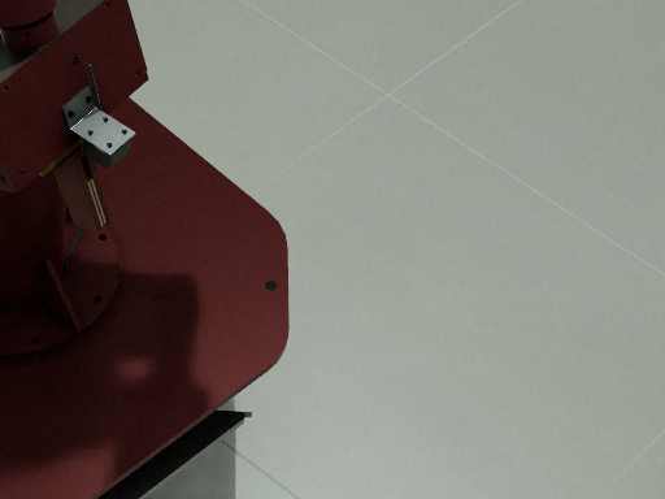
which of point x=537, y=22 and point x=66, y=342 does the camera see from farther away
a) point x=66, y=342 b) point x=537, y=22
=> b) point x=537, y=22
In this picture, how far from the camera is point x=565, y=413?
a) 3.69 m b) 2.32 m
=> b) 2.32 m
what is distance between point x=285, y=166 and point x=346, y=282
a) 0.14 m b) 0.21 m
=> b) 0.21 m
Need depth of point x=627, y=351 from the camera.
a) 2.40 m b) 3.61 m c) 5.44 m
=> a) 2.40 m
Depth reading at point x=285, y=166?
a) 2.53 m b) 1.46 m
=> a) 2.53 m
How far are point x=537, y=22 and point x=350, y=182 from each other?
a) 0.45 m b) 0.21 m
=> a) 0.45 m
